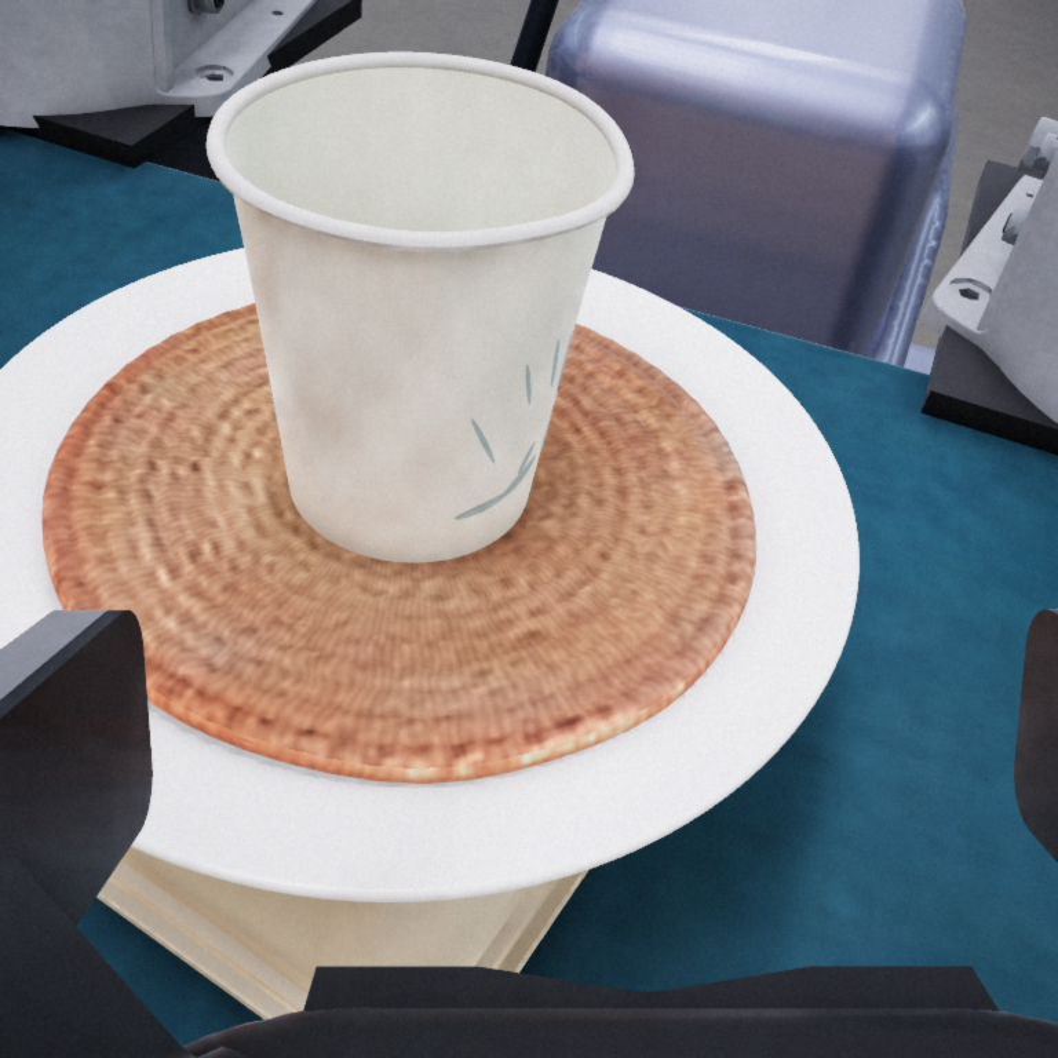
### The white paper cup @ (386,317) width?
Around 6.3 cm across.

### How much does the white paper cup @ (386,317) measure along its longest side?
Estimated 9.8 cm.

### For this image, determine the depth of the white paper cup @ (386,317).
20.0 cm from the camera.

